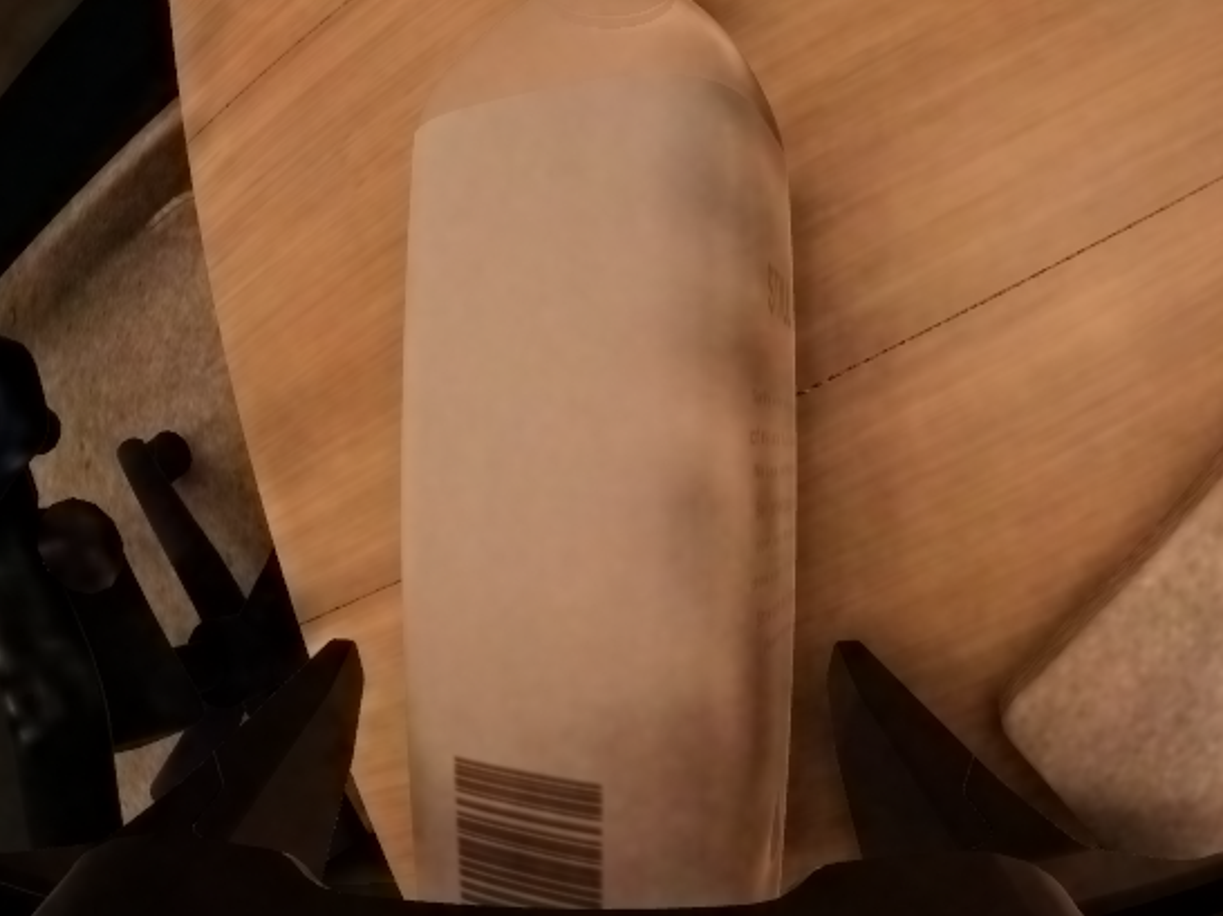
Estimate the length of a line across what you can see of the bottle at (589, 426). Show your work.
Real size ≈ 6.0 cm
Edges: (400, 426), (794, 426)
Apparent size = 794 - 400 = 394 px
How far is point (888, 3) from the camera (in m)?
0.15
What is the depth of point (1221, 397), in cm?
12.0
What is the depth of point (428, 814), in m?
0.11
